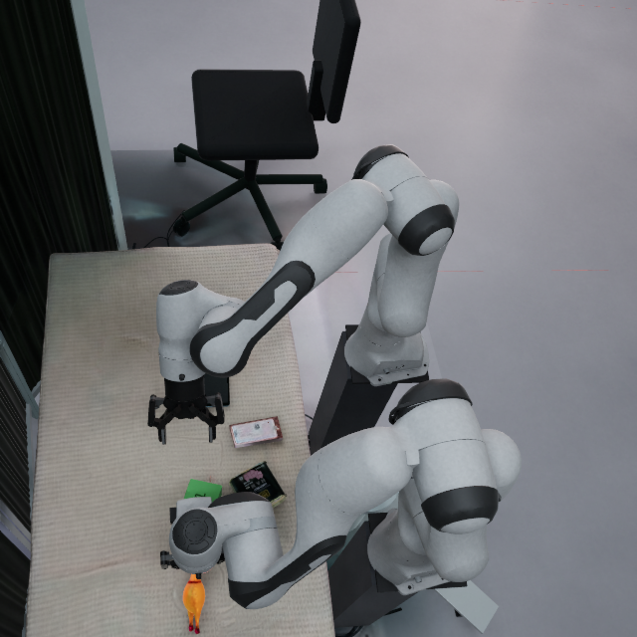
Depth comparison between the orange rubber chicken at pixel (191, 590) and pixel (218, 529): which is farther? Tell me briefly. The farther one is the orange rubber chicken at pixel (191, 590).
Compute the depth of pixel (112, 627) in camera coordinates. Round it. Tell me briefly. 1.4 meters from the camera.
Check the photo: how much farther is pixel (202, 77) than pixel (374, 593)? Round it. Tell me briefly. The gap is 1.0 meters.
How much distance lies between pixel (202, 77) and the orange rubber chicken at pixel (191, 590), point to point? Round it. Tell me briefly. My estimate is 1.9 meters.
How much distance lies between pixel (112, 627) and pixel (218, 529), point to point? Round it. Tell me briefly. It's about 0.5 meters.
